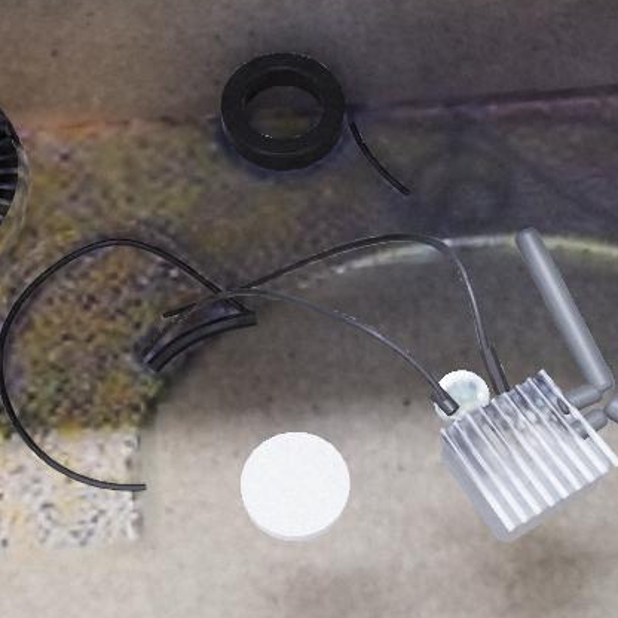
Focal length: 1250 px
**Between the surface at (101, 592) and the surface at (128, 409), how far is it, in feet? Digits only.**
0.6

**i need the depth for the surface at (164, 55)
Answer in feet. Digits only.**
4.4

**Which is at less depth: the surface at (128, 409) or the surface at (404, 39)?**
surface at (128, 409)

**Which has more distance from the camera: the surface at (382, 198) or the surface at (101, 592)?**
surface at (382, 198)

**Depth of the surface at (293, 340) from the viewer, in feet? Digits only.**
4.0

**Work out how far the surface at (511, 76) is from the camera's viewpoint. Answer in feet. Digits only.**
4.4

